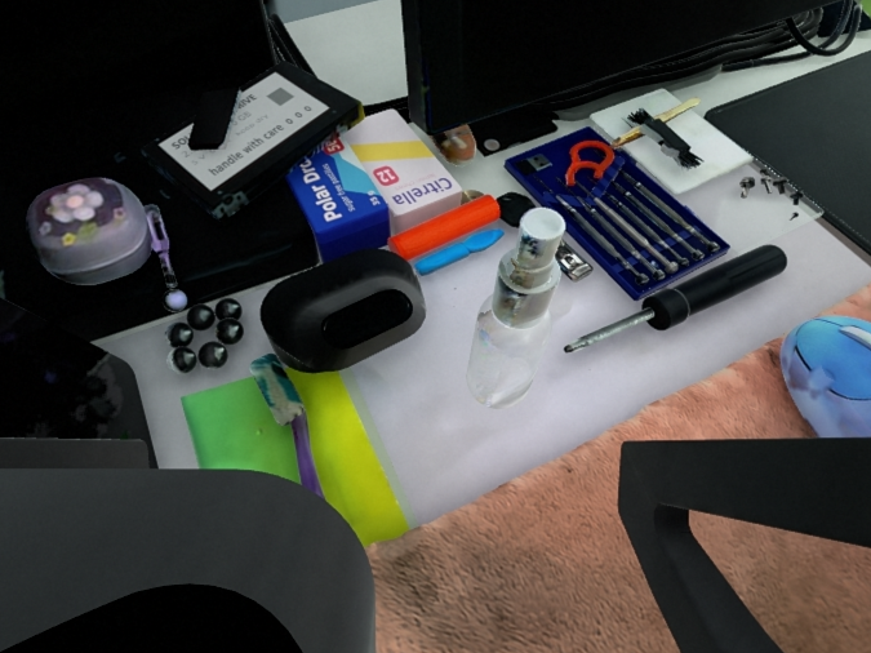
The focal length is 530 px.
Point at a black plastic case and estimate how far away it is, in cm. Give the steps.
Location: (306, 312)
Edge pixels: (269, 341), (419, 282)
Apparent span = sqrt((419 - 269)**2 + (341 - 282)**2) = 161 px
Real span ~ 7.5 cm
Depth = focal length * real span / apparent span = 530 * 7.5 / 161 = 24.7 cm
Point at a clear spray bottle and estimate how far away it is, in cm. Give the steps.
Location: (501, 355)
Edge pixels: (471, 346), (539, 363)
Apparent span = sqrt((539 - 471)**2 + (363 - 346)**2) = 70 px
Real span ~ 2.9 cm
Depth = focal length * real span / apparent span = 530 * 2.9 / 70 = 22.0 cm
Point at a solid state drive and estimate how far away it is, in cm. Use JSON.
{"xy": [287, 106], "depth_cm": 29.8}
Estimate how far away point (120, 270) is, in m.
0.242
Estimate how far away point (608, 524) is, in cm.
20.9
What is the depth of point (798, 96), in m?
0.372
